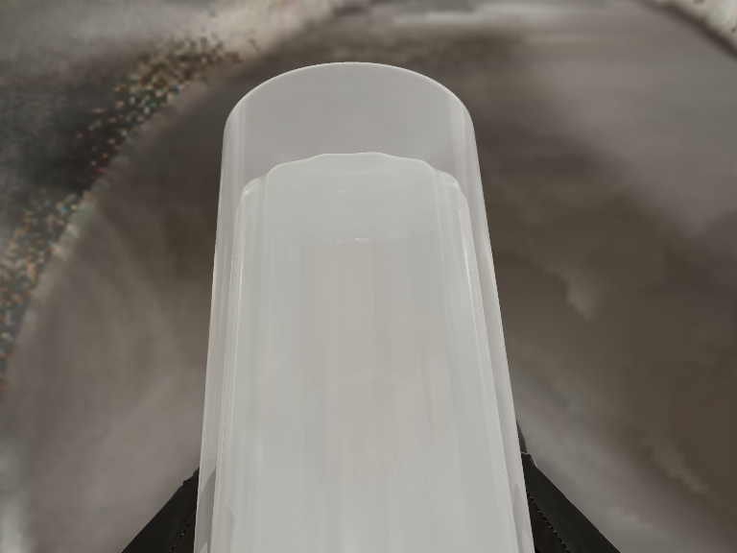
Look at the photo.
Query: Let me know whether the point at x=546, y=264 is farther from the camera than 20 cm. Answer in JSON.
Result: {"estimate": false}
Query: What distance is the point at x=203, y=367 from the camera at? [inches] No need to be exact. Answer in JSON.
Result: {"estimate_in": 5}
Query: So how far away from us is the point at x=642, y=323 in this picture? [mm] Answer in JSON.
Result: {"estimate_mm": 126}
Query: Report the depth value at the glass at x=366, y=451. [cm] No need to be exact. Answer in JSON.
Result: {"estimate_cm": 6}
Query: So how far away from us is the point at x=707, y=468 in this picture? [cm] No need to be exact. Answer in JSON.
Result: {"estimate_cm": 12}
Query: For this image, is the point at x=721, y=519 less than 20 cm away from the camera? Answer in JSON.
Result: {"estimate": true}
